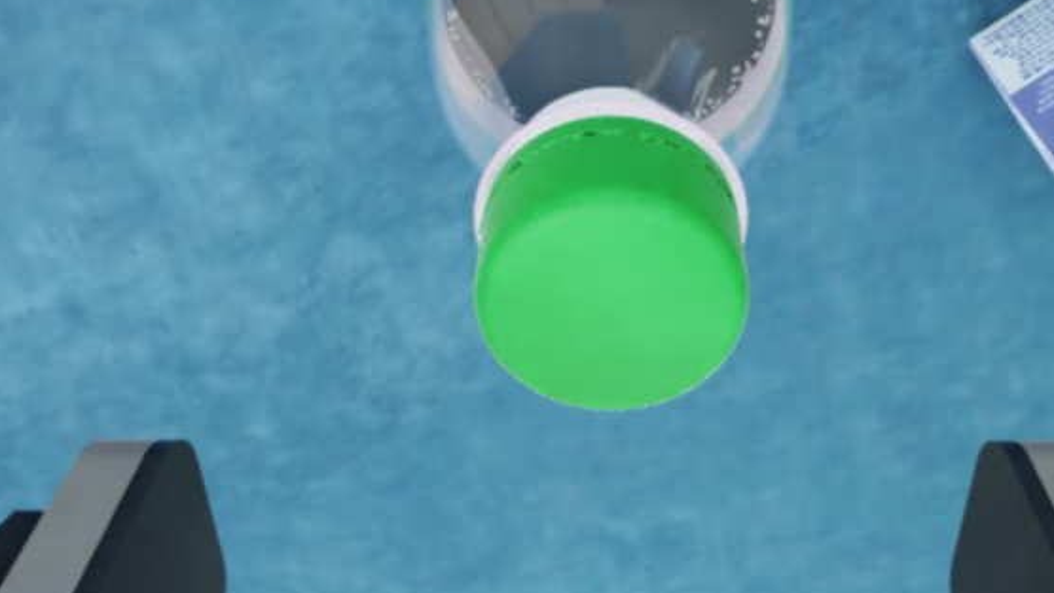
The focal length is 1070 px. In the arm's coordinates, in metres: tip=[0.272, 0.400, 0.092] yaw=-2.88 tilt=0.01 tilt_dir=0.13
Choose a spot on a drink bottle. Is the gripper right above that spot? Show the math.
Drink bottle: pixel (545, 0)
Spot straight below the gripper: (591, 319)
Error right in the image ≈ -0.007 m
Error up in the image ≈ 0.017 m
Image right, in the arm's axes = (cos(yaw), sin(yaw)) = (cos(-2.88), sin(-2.88)) = (-0.966, -0.259)
Image up, in the arm's axes = (-sin(yaw), cos(yaw)) = (0.259, -0.966)
Move = error right × image right + error up × image up = -0.007 × (-0.966, -0.259) + 0.017 × (0.259, -0.966) = (0.011, -0.015) m
Target = tip + move = (0.272, 0.400) + (0.011, -0.015) = (0.283, 0.385) m
Distance to move = √(0.011² + (-0.015)²) = 0.019 m
Lined up (within 0.02 m)? 0.019 < 0.02, so yes
